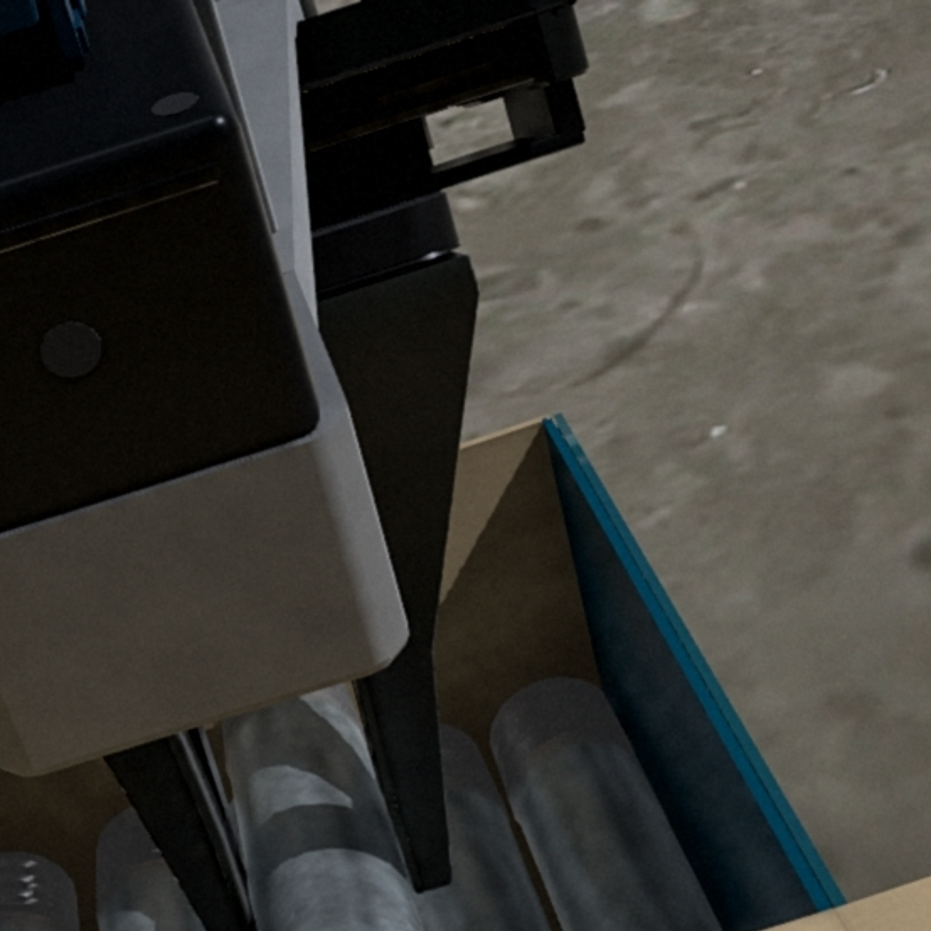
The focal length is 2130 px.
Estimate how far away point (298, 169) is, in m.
0.18
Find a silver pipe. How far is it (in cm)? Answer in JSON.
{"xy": [630, 866], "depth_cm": 27.5}
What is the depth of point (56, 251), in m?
0.13
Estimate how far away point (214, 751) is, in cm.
31.7
